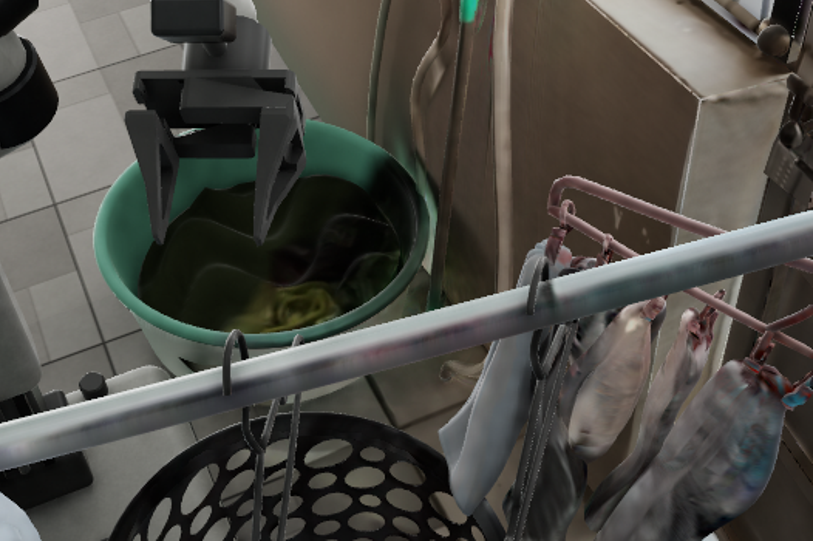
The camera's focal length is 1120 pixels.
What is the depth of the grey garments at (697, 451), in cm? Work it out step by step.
Real size ≈ 10.1 cm
Opposite edges: (641, 422), (765, 486)
Size in the image = √((765 - 641)² + (486 - 422)²) = 140 px
Depth = focal length × real size / size in the image = 1120 × 10.1 / 140 = 80.8 cm
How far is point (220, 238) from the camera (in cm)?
200.8
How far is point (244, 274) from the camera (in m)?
1.927
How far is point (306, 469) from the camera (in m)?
1.290
